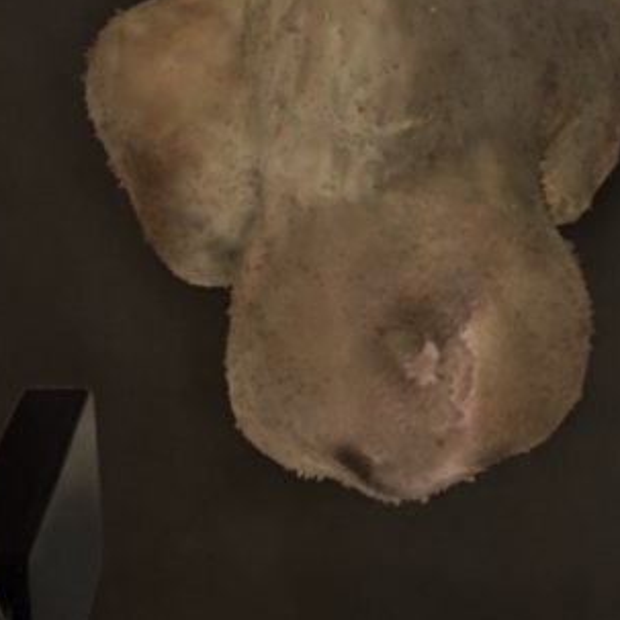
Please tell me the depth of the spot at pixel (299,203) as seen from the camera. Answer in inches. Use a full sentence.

The camera sees the spot at pixel (299,203) at a depth of 9.9 inches.

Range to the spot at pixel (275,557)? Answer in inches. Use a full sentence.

The estimated depth of the spot at pixel (275,557) from the camera is 14.0 inches.

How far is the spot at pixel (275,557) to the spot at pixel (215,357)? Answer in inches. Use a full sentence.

In the real scene, the spot at pixel (275,557) and the spot at pixel (215,357) are separated by 2.0 inches, point to point.

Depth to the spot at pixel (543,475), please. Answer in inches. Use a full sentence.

The spot at pixel (543,475) is at a depth of 13.5 inches.

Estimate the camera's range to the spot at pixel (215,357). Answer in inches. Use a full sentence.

The camera's distance to the spot at pixel (215,357) comes out to 13.3 inches.

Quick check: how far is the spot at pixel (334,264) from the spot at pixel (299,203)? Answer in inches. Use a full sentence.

As the crow flies, the spot at pixel (334,264) to the spot at pixel (299,203) is 0.5 inches.

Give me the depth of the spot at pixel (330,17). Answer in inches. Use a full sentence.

The range from the camera to the spot at pixel (330,17) is 9.0 inches.

